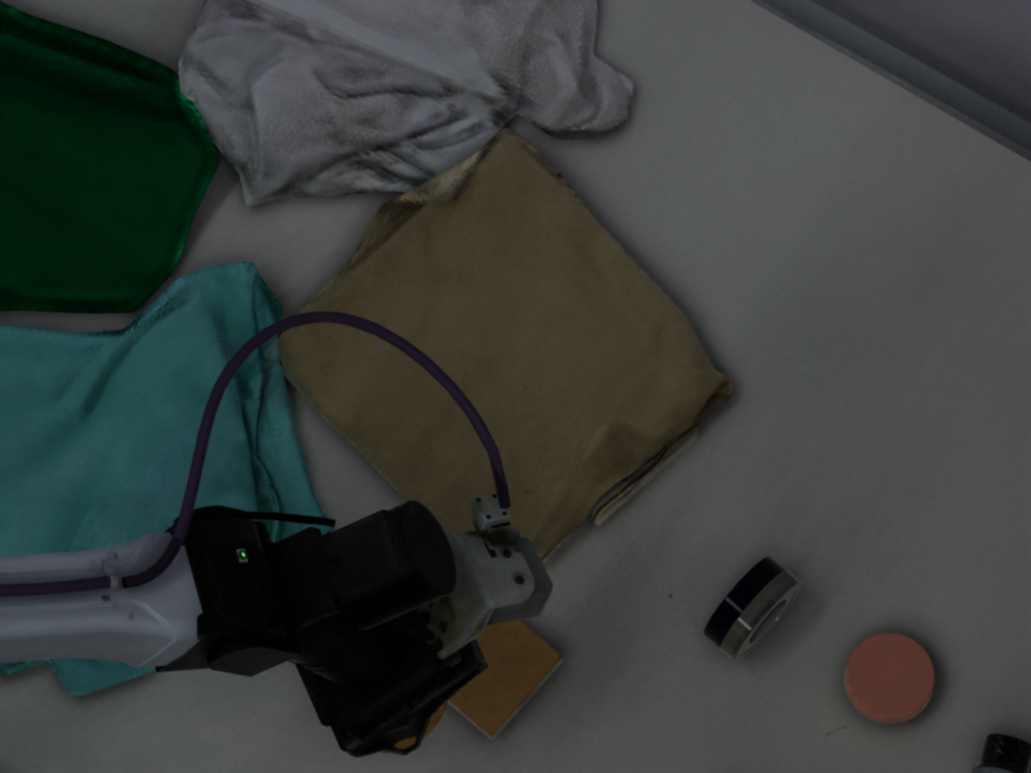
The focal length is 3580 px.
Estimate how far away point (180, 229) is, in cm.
232.1
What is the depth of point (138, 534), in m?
2.246
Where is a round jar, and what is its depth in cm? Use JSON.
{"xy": [767, 614], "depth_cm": 219.6}
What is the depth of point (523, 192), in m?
2.306
